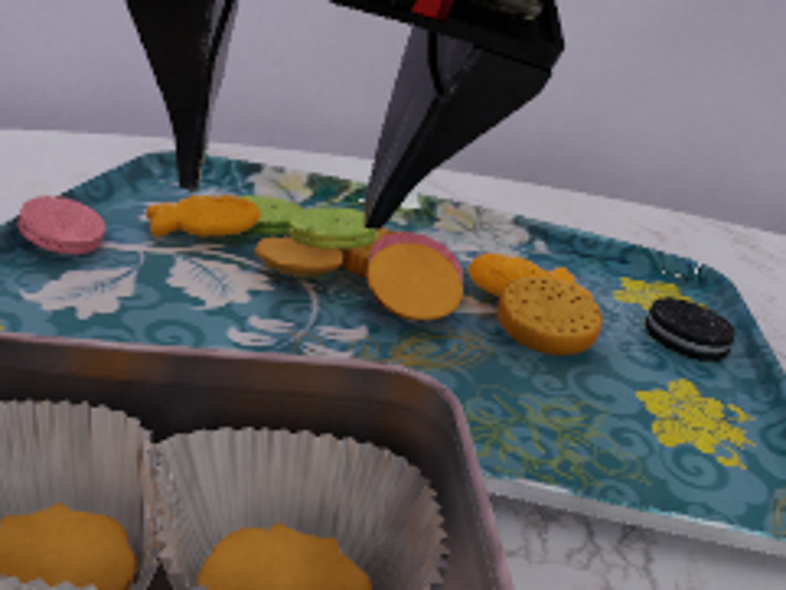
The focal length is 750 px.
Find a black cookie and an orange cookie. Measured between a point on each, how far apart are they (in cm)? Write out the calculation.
Black cookie: at (712, 340), depth ≈ 33.5 cm
Orange cookie: at (415, 288), depth ≈ 32.5 cm
Offset across the image ≈ 14.5 cm
Depth offset = 33.5 − 32.5 = 1.0 cm
Straight-line distance = √(offset across the image² + depth offset²) = √(14.5² + 1.0²) = 14.5 cm
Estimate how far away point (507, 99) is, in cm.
17.9
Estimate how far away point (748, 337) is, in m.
0.360
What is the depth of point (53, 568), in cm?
16.3
